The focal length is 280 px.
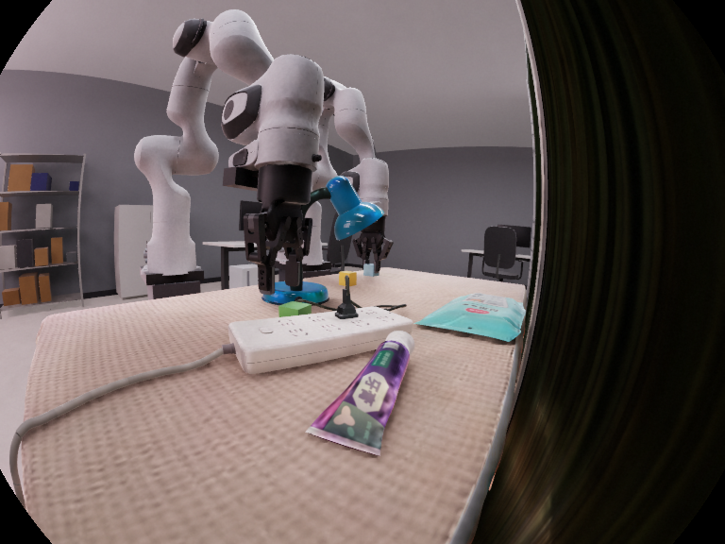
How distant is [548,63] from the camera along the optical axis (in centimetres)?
28.6

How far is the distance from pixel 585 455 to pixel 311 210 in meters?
0.992

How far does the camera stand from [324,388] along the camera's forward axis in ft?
0.796

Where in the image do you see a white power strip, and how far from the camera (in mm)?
(288,347), 268 mm

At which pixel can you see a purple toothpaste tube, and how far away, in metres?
(371, 395), 0.207 metres

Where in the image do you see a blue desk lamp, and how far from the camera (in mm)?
(366,215), 532 mm

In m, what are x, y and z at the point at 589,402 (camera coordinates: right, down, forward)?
(0.221, 0.127, 0.194)

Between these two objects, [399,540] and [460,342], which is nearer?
[399,540]

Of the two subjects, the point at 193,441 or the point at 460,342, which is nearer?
the point at 193,441

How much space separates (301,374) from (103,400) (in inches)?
7.69

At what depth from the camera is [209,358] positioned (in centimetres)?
25.5

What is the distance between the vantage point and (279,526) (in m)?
0.096

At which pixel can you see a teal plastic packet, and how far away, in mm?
(455, 317), 437 mm

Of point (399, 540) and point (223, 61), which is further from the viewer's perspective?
point (223, 61)

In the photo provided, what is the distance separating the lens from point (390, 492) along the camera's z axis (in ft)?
0.414

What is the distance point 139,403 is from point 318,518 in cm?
17.3

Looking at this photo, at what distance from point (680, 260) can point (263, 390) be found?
34.1cm

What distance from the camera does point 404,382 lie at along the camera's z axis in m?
0.262

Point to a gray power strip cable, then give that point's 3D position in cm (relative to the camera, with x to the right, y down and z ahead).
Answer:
(193,365), at (-16.9, 9.3, 24.0)

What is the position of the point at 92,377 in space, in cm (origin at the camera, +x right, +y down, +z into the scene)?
(-26.3, 10.3, 17.5)

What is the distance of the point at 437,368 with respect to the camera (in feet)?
0.957

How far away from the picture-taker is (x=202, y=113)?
0.608 metres
